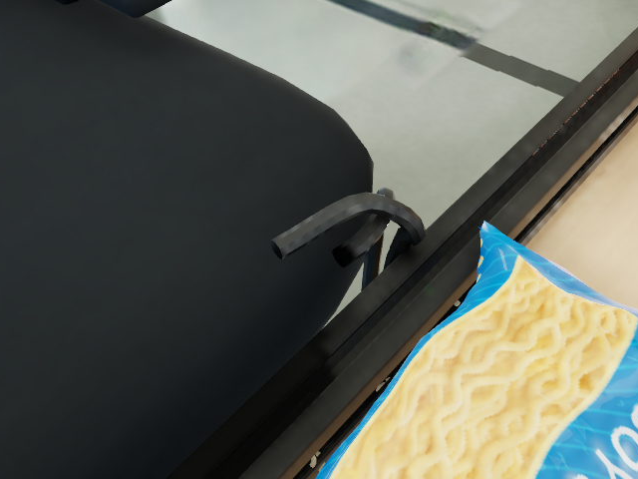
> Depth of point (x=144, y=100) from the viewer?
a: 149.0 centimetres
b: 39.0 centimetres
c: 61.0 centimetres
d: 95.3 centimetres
c: 61.0 centimetres
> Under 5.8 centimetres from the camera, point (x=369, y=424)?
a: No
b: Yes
a: No
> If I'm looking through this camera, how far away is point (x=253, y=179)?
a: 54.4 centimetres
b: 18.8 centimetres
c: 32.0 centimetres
a: 54.4 centimetres
